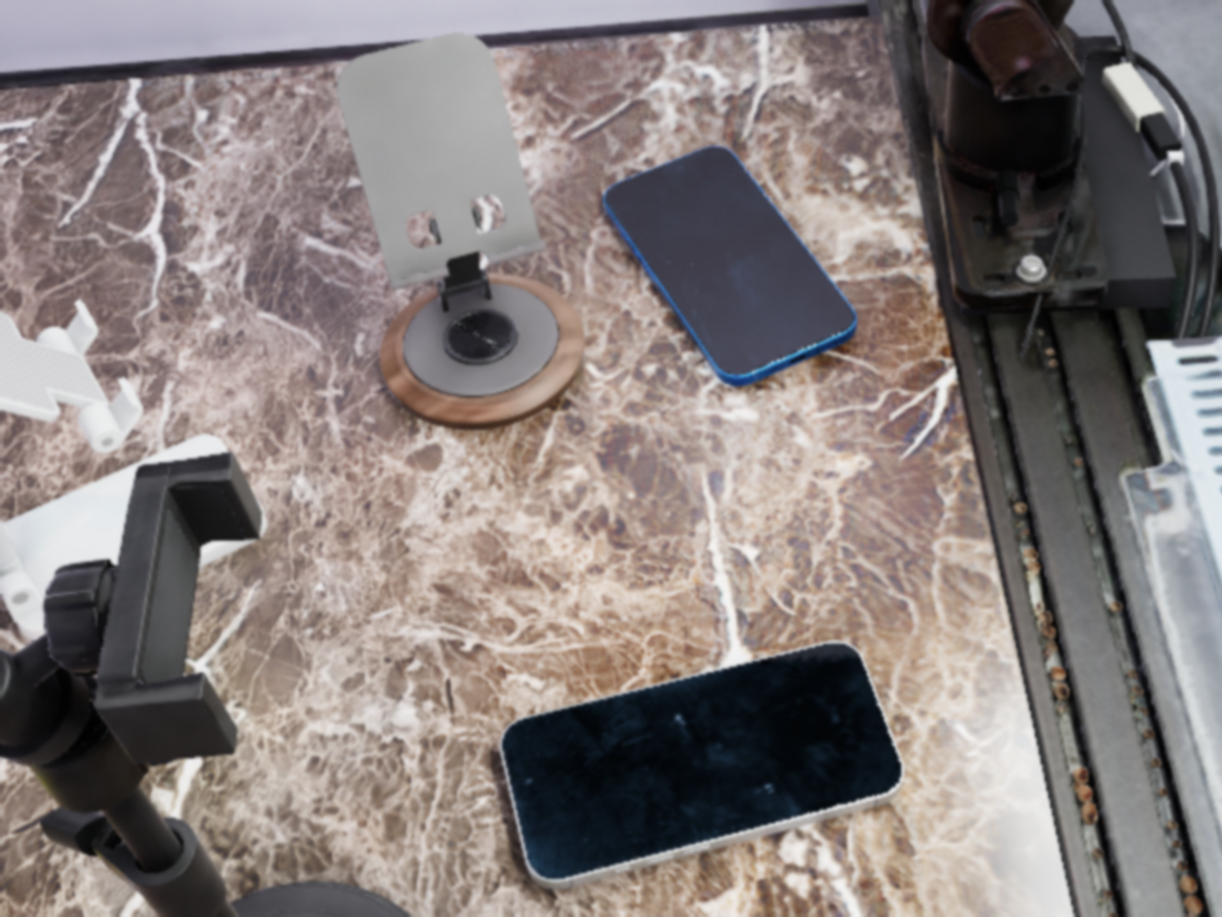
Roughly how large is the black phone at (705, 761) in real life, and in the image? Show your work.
True size ≈ 14.7 cm
Opposite edges: (513, 810), (885, 717)
Size in pixels = √((885 - 513)² + (810 - 717)²) = 383 px
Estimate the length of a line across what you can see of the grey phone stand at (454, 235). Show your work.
True size ≈ 17.1 cm
Opposite edges: (408, 44), (501, 427)
Size in pixels = √((501 - 408)² + (427 - 44)²) = 394 px
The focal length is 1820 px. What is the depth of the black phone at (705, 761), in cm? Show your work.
Distance = focal length · true size / size in pixels = 1820 · 14.7 / 383 = 69.9 cm
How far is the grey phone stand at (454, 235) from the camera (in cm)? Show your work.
Distance = focal length · true size / size in pixels = 1820 · 17.1 / 394 = 79.0 cm
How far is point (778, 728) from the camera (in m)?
0.702
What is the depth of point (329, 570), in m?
0.772
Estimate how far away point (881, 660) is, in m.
0.733
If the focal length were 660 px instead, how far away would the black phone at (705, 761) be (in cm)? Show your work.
Distance = focal length · true size / size in pixels = 660 · 14.7 / 383 = 25.3 cm
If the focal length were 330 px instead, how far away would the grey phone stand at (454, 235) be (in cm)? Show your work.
Distance = focal length · true size / size in pixels = 330 · 17.1 / 394 = 14.3 cm
